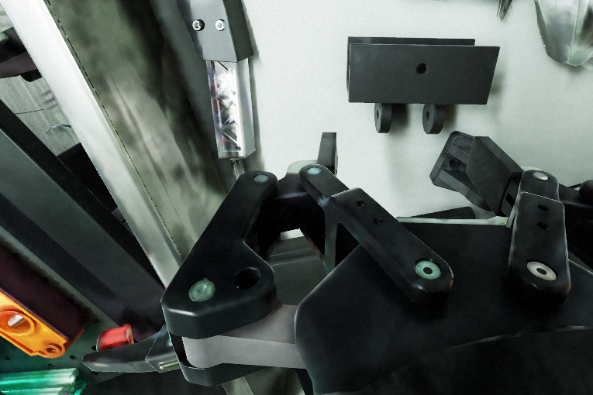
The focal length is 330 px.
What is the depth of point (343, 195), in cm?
9.8
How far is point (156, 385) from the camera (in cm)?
31.8
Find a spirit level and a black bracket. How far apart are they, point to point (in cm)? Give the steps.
Spirit level: at (15, 290), depth ≈ 22.2 cm
Black bracket: at (415, 73), depth ≈ 17.2 cm
Offset across the image ≈ 29.0 cm
Depth offset = 22.2 − 17.2 = 5.0 cm
Distance = √(offset across the image² + depth offset²) = √(29.0² + 5.0²) = 29.4 cm
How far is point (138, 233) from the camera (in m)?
0.174
